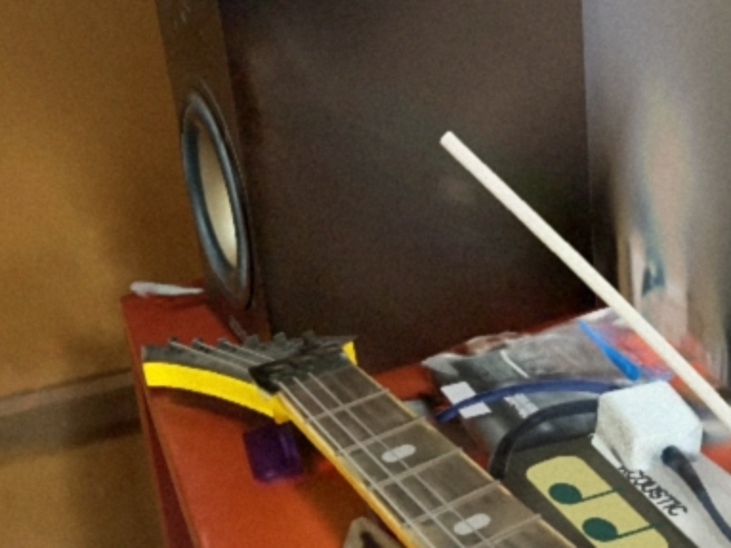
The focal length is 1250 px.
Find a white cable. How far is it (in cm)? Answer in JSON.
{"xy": [693, 380], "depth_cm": 32.6}
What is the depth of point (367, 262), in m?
0.72
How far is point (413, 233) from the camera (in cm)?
72.9
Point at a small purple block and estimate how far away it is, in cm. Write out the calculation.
Pixel: (277, 447)
Edges: (248, 462), (295, 448)
Span in the image = sqrt((295 - 248)^2 + (462 - 448)^2) = 49 px
Real span: about 2.6 cm
Distance = focal length * real span / span in the image = 1250 * 2.6 / 49 = 66.3 cm
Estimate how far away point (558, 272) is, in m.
0.78
